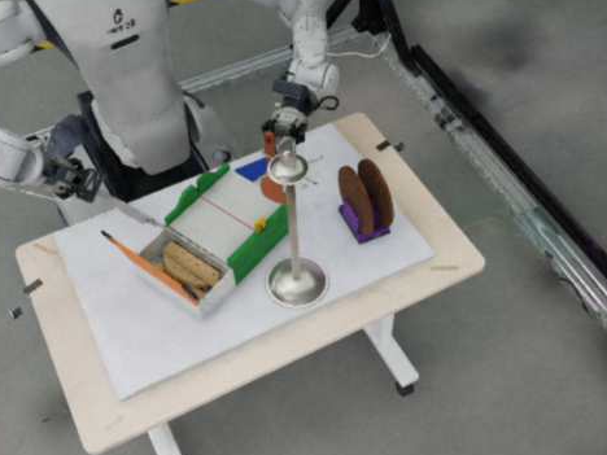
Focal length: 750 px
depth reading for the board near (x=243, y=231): 1.8 m
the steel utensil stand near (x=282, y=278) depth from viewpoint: 1.7 m
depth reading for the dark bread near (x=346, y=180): 1.8 m
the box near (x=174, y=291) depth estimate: 1.7 m
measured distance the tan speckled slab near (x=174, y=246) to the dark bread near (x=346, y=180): 0.4 m
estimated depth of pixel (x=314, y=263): 1.8 m
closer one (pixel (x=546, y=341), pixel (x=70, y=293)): pixel (x=70, y=293)
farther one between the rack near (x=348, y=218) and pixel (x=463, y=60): pixel (x=463, y=60)
